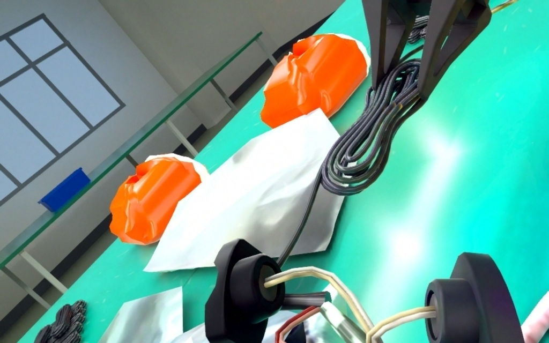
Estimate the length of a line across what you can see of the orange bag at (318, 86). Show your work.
Real size: about 16.3 cm
Opposite edges: (283, 57), (341, 106)
Size in pixels = sqrt((341 - 283)^2 + (106 - 57)^2) = 76 px
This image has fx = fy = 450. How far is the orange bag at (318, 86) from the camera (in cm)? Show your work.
Depth = focal length * real size / size in pixels = 450 * 16.3 / 76 = 96.5 cm
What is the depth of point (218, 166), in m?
1.209
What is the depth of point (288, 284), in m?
0.515
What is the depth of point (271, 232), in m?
0.650
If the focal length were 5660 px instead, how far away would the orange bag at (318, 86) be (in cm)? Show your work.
Depth = focal length * real size / size in pixels = 5660 * 16.3 / 76 = 1213.9 cm
